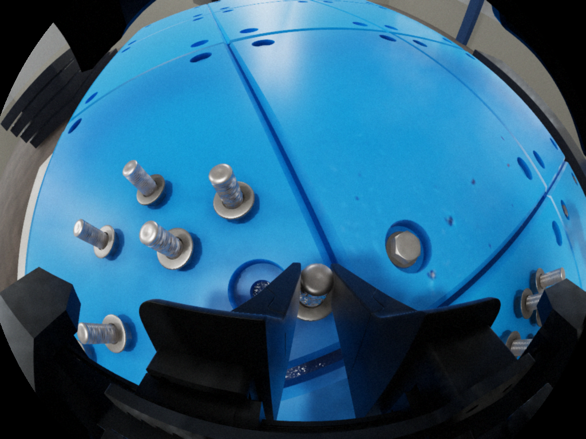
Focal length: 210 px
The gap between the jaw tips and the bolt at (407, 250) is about 92 millimeters.
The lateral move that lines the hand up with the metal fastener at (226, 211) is 61 millimeters to the left.
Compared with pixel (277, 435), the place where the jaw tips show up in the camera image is higher.
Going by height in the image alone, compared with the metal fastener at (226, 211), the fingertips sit lower.
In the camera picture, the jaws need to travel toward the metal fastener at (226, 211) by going up.
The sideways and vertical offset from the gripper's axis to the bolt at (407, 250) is 79 millimeters to the right and 10 millimeters down.
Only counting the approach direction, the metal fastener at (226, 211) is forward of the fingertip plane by 50 millimeters.
